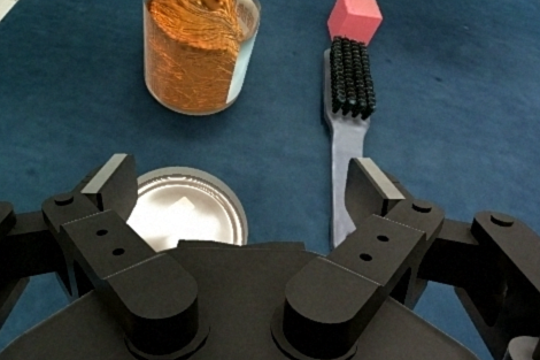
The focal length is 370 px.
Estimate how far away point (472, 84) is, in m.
0.379
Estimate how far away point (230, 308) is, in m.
0.069
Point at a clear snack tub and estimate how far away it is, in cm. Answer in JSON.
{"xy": [199, 44], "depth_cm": 22.8}
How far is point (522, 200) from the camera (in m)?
0.302
